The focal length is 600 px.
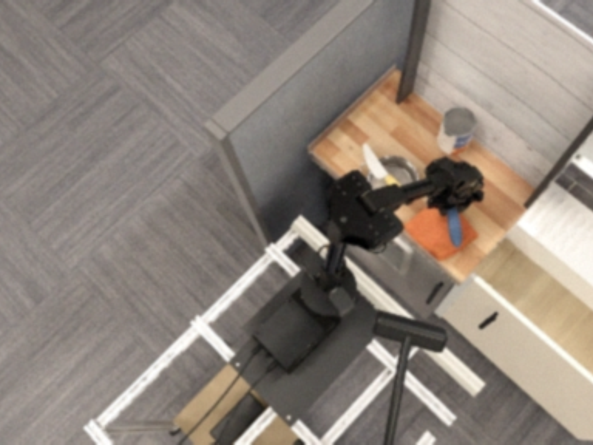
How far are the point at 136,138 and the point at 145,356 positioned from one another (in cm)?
68.5

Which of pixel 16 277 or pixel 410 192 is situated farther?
pixel 16 277

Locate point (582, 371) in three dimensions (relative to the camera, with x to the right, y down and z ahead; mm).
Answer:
(556, 289, 1146)

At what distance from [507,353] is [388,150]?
605 mm

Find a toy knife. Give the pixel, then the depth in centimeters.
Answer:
[371, 158], 115.8 centimeters

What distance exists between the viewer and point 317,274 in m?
1.000

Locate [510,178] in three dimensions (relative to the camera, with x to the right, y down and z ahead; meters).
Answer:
(0.418, -0.086, 1.160)

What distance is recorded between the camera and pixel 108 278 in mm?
1799

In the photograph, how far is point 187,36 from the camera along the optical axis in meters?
2.045

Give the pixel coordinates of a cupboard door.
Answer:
(521, 348)

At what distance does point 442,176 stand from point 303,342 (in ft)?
1.236

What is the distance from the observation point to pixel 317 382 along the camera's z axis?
1071mm

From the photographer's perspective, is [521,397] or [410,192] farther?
[521,397]

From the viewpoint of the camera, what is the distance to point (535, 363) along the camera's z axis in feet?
4.347

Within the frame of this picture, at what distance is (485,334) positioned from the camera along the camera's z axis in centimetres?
145.2

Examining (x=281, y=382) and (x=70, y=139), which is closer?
(x=281, y=382)

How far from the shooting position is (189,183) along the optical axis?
187.4 cm

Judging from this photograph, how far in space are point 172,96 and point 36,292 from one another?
732 millimetres

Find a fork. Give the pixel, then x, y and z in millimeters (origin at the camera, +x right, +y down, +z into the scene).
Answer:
(457, 232), at (296, 18, 1092)

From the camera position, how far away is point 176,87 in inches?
78.17
